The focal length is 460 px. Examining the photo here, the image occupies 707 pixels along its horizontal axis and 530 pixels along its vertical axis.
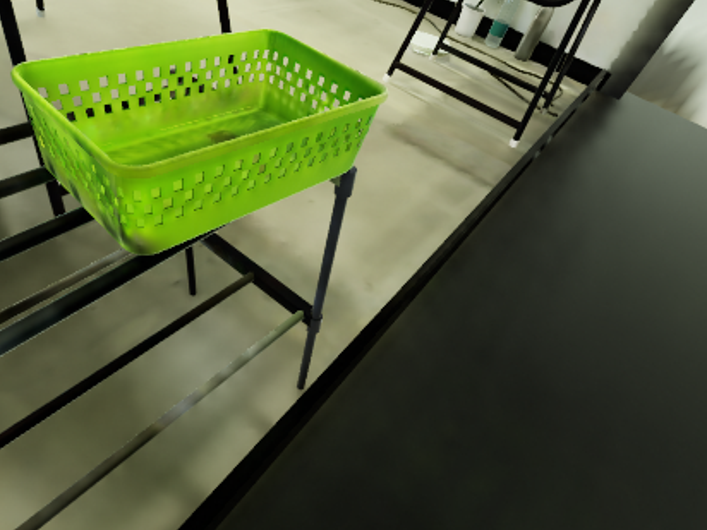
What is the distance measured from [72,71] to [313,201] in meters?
0.788

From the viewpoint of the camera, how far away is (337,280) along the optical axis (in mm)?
951

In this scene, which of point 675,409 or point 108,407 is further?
point 675,409

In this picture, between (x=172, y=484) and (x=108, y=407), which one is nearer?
(x=172, y=484)

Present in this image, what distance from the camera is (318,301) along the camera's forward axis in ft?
1.947

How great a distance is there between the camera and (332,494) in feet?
2.067

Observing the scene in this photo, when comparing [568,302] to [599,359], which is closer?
[599,359]

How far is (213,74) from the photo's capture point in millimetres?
453

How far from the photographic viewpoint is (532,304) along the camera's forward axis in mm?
1096

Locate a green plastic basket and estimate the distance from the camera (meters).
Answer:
(124, 184), 0.265 meters

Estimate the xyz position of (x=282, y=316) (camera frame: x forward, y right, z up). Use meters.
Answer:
(0.835, -0.140, -0.099)

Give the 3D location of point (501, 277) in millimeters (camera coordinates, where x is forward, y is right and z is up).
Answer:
(1136, 338, -35)

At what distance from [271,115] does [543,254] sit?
3.121 feet

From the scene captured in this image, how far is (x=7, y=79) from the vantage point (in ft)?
3.618

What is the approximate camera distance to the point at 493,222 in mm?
1306

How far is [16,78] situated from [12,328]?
0.584 ft

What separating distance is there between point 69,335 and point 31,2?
54.66 inches

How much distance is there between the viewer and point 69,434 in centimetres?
56.4
